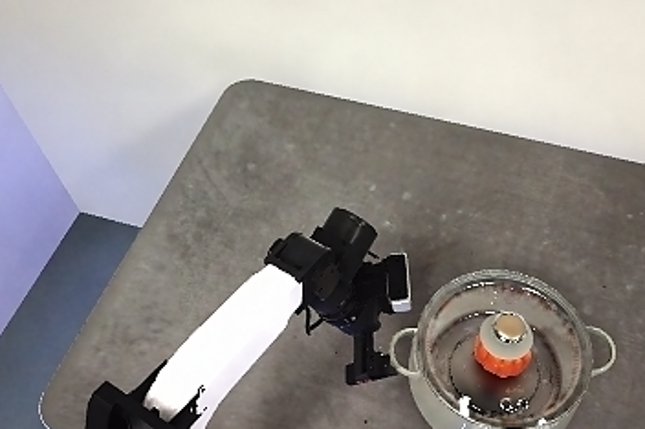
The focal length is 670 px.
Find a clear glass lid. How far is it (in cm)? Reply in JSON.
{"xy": [482, 347], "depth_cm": 88.6}
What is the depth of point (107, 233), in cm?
210.8
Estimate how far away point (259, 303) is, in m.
0.635
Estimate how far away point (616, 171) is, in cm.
124.1
